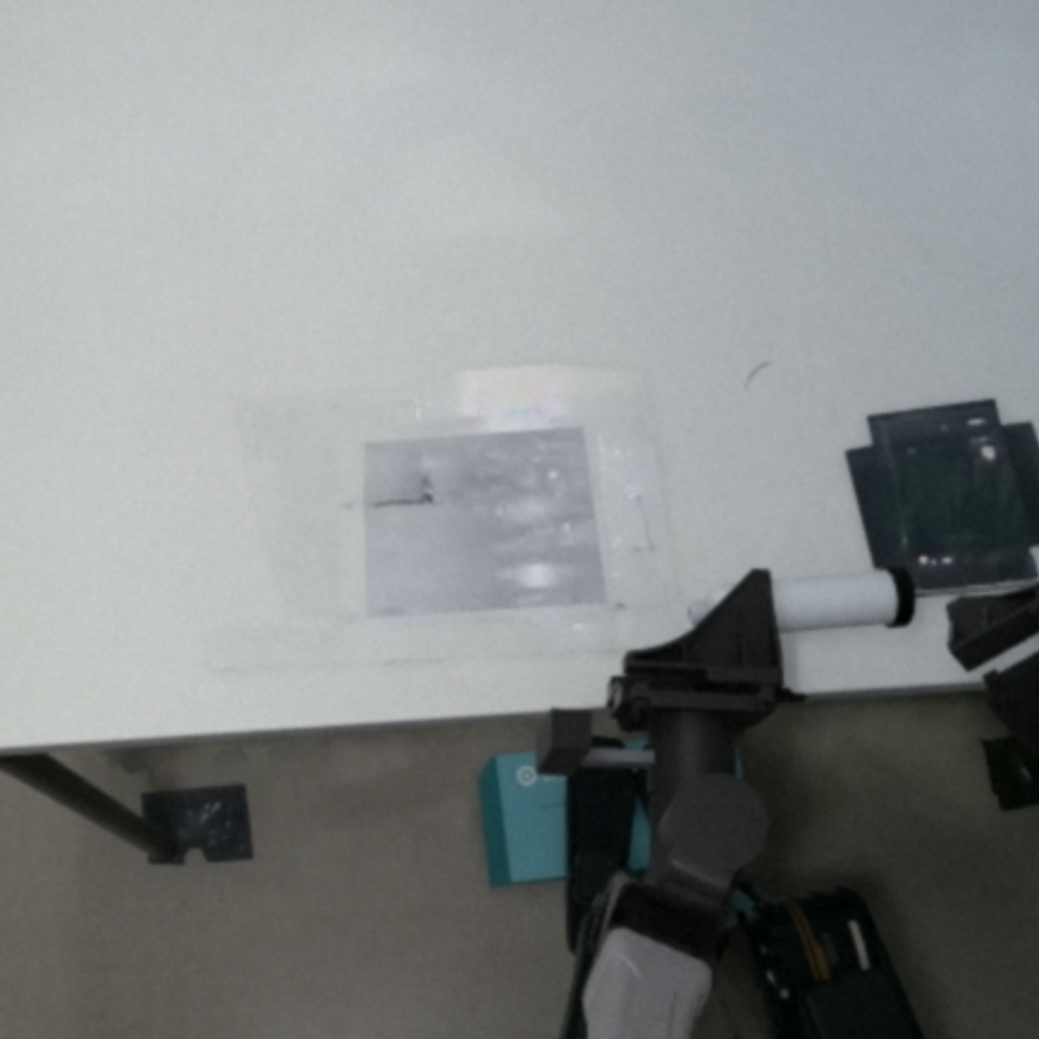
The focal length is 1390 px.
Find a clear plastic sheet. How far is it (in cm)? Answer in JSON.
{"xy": [364, 505], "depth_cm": 108.9}
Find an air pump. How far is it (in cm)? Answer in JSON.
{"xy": [825, 598], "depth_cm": 92.5}
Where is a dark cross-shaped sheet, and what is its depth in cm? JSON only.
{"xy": [985, 512], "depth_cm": 107.1}
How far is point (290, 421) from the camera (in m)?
1.11
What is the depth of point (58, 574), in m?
1.08
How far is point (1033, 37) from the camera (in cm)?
121.1
